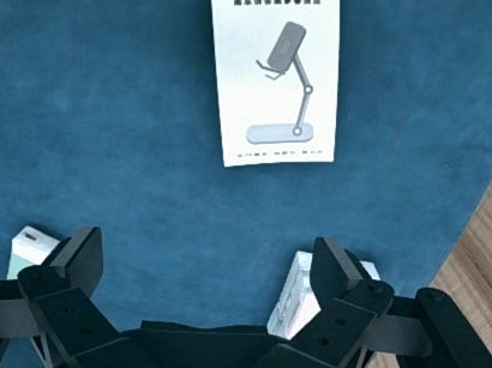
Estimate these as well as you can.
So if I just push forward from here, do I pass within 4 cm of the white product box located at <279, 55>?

No

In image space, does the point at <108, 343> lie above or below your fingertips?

Below

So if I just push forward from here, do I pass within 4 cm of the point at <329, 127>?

No

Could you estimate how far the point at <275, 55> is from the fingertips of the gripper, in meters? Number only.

0.109

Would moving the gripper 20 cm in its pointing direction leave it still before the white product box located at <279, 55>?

No

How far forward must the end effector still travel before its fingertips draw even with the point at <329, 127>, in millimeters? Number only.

72

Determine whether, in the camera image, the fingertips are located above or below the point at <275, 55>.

Below

